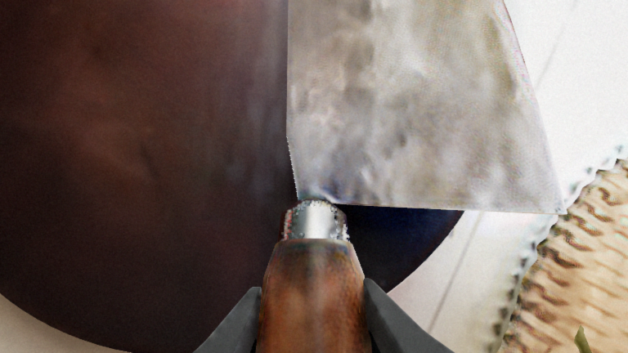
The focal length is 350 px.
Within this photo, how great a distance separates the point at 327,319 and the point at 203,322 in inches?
4.52

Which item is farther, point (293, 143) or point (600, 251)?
point (600, 251)

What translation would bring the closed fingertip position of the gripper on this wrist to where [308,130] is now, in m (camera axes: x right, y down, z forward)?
(-0.001, -0.056, 0.021)

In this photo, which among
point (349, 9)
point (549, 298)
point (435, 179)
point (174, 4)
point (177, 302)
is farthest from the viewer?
point (174, 4)

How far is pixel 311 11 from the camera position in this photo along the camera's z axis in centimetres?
15.7

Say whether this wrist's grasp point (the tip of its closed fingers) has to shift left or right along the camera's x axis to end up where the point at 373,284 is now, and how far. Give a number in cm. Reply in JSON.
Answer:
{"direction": "right", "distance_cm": 1.8}

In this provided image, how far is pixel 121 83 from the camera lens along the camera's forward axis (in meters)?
0.214

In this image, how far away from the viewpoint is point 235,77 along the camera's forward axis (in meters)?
0.216

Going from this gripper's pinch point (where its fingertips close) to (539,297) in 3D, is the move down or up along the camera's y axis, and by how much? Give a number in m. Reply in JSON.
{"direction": "down", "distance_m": 0.033}

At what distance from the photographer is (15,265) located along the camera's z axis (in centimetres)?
18.5

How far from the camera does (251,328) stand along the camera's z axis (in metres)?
0.088

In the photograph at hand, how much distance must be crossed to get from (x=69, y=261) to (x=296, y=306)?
159 millimetres

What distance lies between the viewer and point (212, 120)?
208mm

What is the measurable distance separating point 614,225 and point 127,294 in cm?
29.6

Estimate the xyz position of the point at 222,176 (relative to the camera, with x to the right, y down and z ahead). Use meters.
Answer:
(-0.052, 0.000, 0.199)

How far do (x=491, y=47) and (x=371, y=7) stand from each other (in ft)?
0.192

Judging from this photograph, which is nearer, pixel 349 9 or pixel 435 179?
pixel 435 179

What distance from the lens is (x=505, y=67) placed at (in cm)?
15.5

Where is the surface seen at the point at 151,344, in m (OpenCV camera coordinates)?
(-0.082, 0.085, 0.175)

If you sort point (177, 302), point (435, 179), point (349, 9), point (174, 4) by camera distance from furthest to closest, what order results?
point (174, 4) > point (177, 302) > point (349, 9) > point (435, 179)

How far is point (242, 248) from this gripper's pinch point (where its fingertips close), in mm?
88

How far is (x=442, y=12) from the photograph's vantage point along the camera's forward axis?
0.166 m

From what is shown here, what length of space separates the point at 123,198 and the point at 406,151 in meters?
0.158

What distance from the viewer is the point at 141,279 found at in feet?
0.603

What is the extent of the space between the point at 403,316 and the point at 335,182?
54mm

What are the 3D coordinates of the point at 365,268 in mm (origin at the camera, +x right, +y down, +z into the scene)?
(27, 49, 186)

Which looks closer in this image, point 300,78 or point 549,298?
point 300,78
